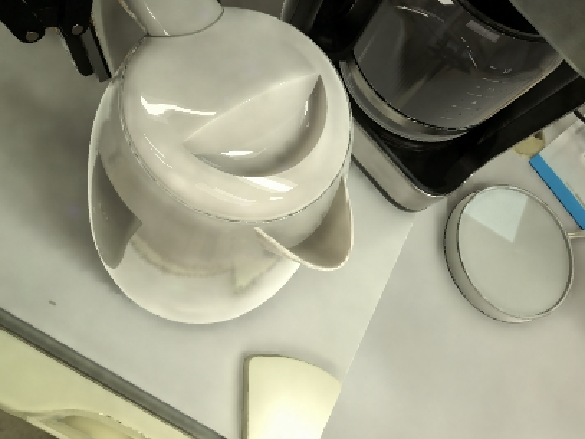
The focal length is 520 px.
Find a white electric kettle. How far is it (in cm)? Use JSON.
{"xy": [247, 207], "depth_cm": 21.6}
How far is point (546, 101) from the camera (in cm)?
35.7
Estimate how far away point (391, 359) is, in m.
0.55
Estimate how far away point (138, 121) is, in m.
0.21
